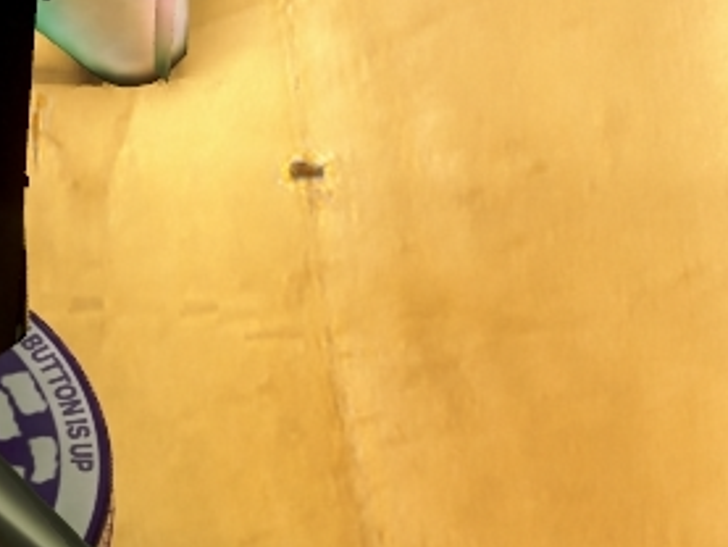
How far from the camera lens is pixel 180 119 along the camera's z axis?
63.8 centimetres

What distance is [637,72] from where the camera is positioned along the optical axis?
65.8 centimetres

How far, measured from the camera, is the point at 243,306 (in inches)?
24.13

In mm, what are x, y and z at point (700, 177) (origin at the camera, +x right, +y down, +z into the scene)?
(59, -17, 644)

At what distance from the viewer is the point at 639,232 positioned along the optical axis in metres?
0.634

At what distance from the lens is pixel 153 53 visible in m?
0.639

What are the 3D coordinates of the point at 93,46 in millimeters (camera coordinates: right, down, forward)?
(-47, -39, 634)

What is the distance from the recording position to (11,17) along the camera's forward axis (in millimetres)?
333

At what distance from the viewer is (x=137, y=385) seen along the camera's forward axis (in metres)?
0.600

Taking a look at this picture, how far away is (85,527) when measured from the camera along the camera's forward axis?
0.413 meters

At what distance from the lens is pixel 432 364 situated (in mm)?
610
